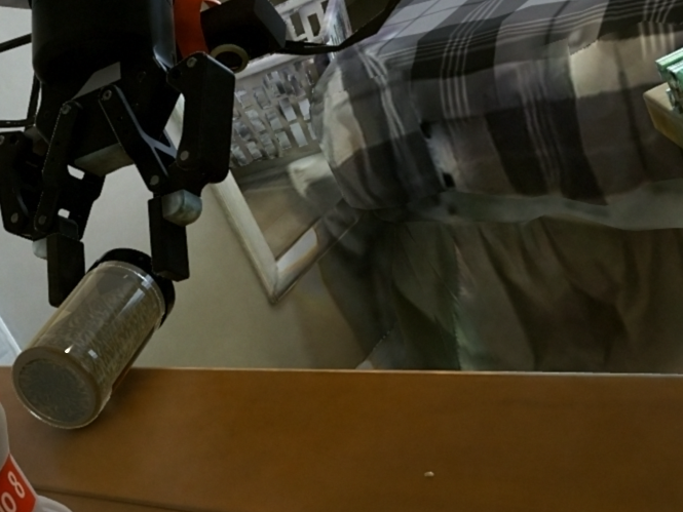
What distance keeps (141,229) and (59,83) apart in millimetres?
1245

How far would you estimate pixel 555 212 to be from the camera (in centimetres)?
176.5

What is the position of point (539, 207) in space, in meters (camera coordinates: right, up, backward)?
(0.292, 0.072, -1.751)

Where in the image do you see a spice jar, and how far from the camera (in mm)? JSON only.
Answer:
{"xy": [93, 364], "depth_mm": 503}

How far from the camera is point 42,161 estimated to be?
621mm

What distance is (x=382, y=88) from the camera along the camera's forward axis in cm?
178.5

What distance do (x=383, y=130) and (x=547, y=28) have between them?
31.0 cm

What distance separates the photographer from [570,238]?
1.78m

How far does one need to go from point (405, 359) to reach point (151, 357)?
606mm

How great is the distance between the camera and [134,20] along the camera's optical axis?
58.2 cm

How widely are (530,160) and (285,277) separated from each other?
0.55m

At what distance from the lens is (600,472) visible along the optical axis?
1.126ft

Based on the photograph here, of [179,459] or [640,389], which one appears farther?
[179,459]

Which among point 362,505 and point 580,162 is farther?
point 580,162

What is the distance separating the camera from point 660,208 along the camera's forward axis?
1633mm

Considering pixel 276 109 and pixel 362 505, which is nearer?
pixel 362 505

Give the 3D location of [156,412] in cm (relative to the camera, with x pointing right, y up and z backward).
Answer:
(-7.8, -6.7, -49.8)

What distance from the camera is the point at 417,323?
7.035 feet
